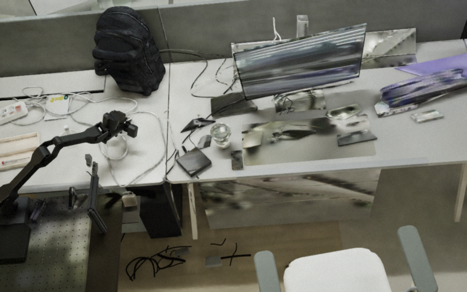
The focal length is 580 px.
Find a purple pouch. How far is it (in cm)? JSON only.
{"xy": [401, 94], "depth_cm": 288.3}
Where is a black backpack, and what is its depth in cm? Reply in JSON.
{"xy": [129, 53], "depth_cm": 281.1}
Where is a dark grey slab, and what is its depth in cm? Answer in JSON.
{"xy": [351, 137], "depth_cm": 282.1}
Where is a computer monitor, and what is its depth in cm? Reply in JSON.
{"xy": [277, 67], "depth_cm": 272.8}
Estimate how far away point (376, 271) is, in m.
2.741
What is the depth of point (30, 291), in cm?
250.1
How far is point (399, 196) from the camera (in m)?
3.433
